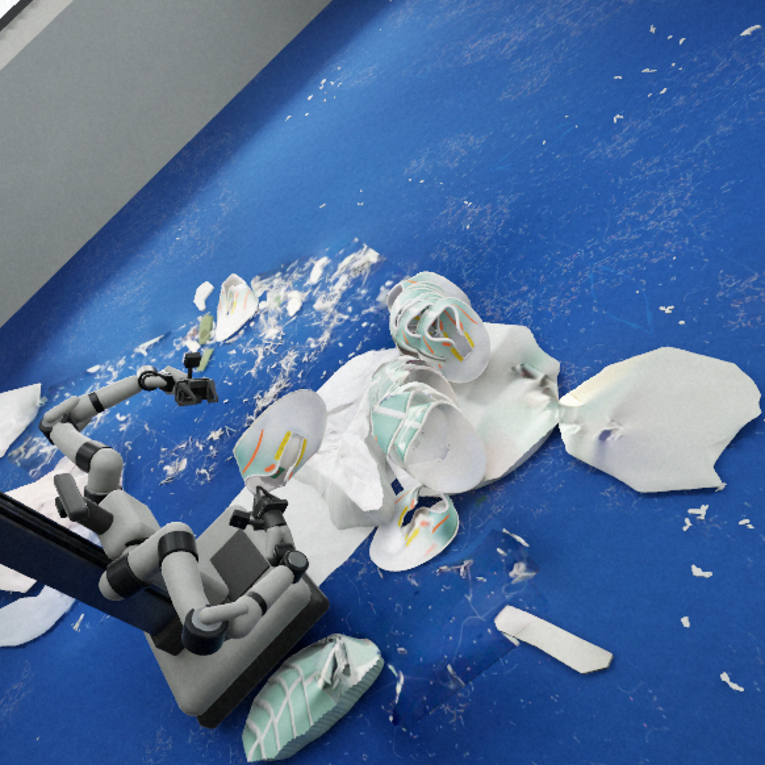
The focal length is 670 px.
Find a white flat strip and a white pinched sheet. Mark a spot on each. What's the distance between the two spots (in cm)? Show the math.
White flat strip: pixel (600, 660), depth: about 151.8 cm
White pinched sheet: pixel (646, 408), depth: about 175.0 cm
Gap across the image: about 61.6 cm
Depth gap = 175.0 - 151.8 = 23.2 cm
Total distance = sqrt(gap across the image^2 + depth gap^2) = sqrt(61.6^2 + 23.2^2) = 65.8 cm
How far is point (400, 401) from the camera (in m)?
1.728
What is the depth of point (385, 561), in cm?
195.6
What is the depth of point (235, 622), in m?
1.413
